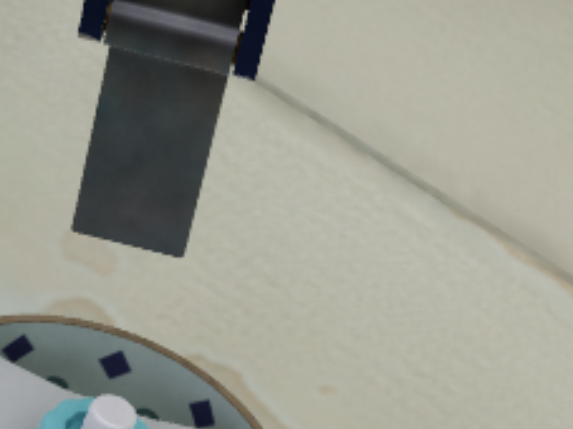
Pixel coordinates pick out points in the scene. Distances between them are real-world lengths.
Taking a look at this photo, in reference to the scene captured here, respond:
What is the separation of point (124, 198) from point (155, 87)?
0.090ft

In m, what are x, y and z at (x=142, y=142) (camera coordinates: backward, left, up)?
(-0.548, 0.026, 0.013)

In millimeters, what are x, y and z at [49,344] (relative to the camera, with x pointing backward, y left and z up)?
(-581, 46, -25)

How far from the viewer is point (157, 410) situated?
58.9 cm

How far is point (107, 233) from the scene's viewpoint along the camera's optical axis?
1.848 feet

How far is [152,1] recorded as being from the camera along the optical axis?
1.671 feet

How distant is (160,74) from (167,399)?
79mm

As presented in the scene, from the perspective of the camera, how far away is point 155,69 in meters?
0.537

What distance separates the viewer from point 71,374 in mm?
587

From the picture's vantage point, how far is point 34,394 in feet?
1.856

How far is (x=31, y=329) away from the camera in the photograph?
1.892 ft

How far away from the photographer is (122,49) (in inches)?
21.06

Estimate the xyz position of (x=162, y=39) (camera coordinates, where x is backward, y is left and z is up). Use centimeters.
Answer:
(-50.8, 2.1, 3.0)

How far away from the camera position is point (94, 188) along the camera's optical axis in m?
0.556
